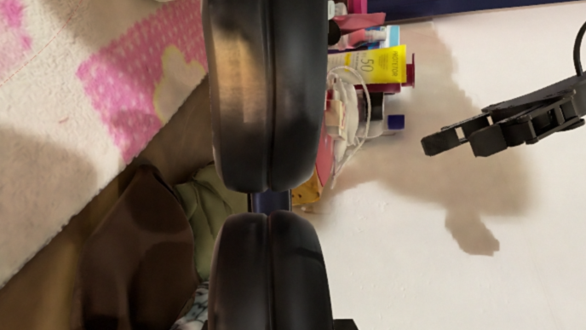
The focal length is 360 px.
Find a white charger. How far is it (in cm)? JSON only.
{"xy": [334, 128], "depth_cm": 52.1}
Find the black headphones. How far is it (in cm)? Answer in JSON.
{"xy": [249, 14], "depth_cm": 8.3}
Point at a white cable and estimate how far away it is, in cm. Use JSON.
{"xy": [369, 107], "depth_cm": 56.4}
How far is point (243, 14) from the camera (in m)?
0.083
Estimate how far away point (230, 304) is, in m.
0.091
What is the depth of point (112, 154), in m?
0.228
